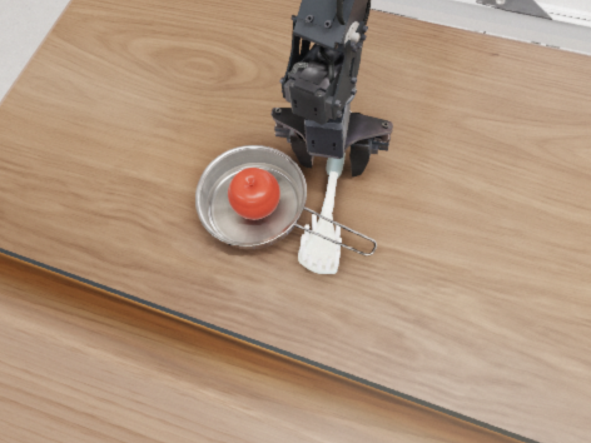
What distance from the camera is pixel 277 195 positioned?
50.6 centimetres

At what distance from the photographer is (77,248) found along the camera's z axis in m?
0.532

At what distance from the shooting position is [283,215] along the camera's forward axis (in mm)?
526

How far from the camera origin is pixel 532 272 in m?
0.486

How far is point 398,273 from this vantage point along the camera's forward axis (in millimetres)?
496

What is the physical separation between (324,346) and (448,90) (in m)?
0.277

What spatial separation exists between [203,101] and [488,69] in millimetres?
284

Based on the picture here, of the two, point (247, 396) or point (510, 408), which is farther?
point (510, 408)

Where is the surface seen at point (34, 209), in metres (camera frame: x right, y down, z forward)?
(-0.242, -0.011, 0.553)

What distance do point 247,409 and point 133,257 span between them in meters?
0.212

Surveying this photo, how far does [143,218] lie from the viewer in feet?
1.770

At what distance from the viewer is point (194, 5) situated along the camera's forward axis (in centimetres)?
64.9

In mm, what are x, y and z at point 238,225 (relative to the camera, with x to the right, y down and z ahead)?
(-51, 4, 526)

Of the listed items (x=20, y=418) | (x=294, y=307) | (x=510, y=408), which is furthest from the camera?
(x=294, y=307)

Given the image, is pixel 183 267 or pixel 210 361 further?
pixel 183 267

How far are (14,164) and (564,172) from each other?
515mm

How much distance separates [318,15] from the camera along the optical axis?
374mm
